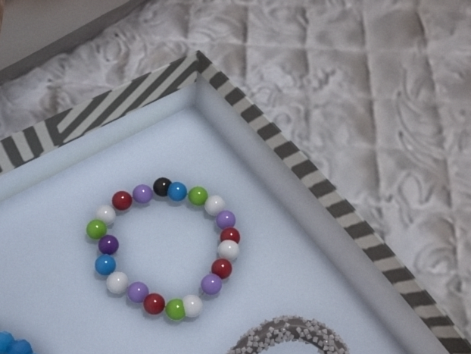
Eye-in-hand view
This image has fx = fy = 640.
Looking at the picture, what's the actual width of the multicolour round bead bracelet at (176,190)? A rough figure will do.

7 centimeters, roughly.

Tell me the distance between the grey crystal-covered bangle at (318,334) and the blue beaded bracelet at (4,343). A rough figure will do.

My estimate is 13 centimeters.

Which is farther out, the grey crystal-covered bangle at (318,334) or the blue beaded bracelet at (4,343)?

Probably the blue beaded bracelet.

